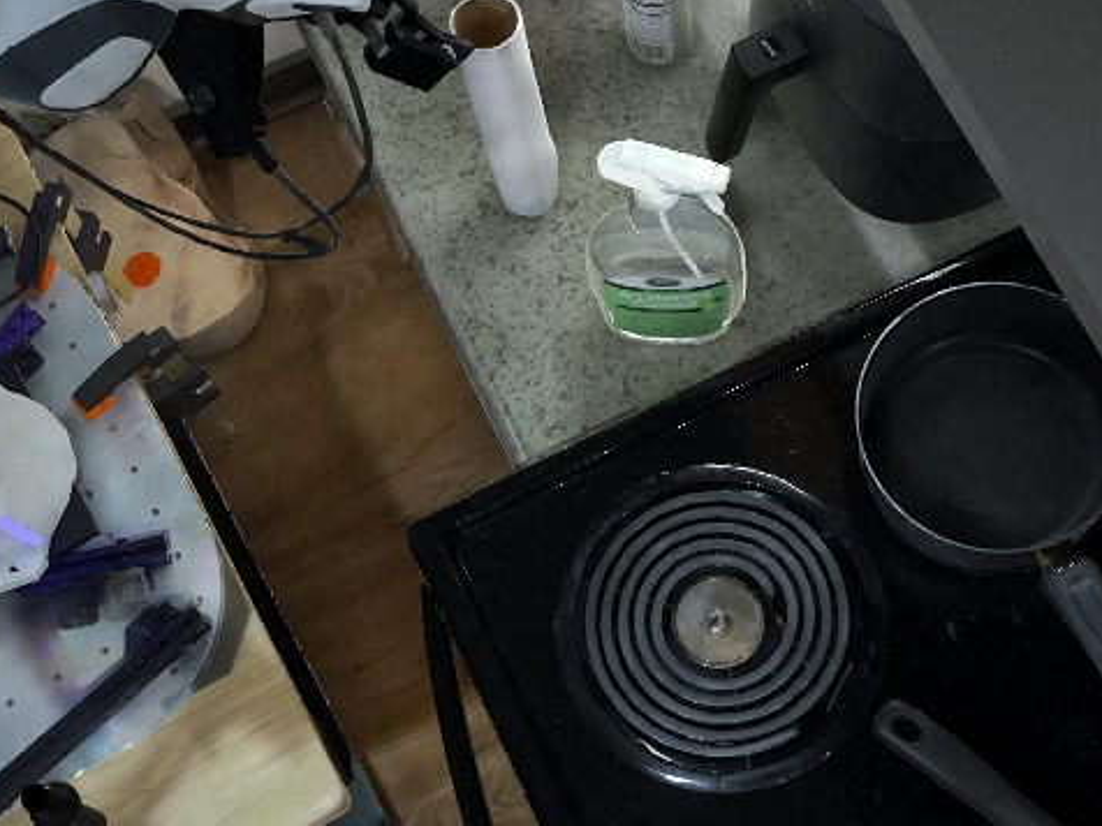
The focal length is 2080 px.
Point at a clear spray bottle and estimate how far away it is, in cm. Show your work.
Position in the image: (658, 255)
Endpoints: (585, 266), (745, 266)
Span in pixels = 745 - 585 = 160 px
Actual span ≈ 11.6 cm
Distance = focal length * actual span / span in pixels = 2080 * 11.6 / 160 = 150.8 cm
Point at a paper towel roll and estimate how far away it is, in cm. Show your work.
Position in the image: (494, 100)
Endpoints: (474, 113), (538, 95)
Span in pixels = sqrt((538 - 474)^2 + (113 - 95)^2) = 66 px
Actual span ≈ 4.8 cm
Distance = focal length * actual span / span in pixels = 2080 * 4.8 / 66 = 151.3 cm
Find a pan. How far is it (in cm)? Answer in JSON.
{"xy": [938, 743], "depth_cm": 133.9}
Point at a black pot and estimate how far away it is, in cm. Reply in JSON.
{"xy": [1001, 424], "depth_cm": 149.4}
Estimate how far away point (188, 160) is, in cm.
245.9
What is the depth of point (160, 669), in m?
1.575
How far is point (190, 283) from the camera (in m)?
2.299
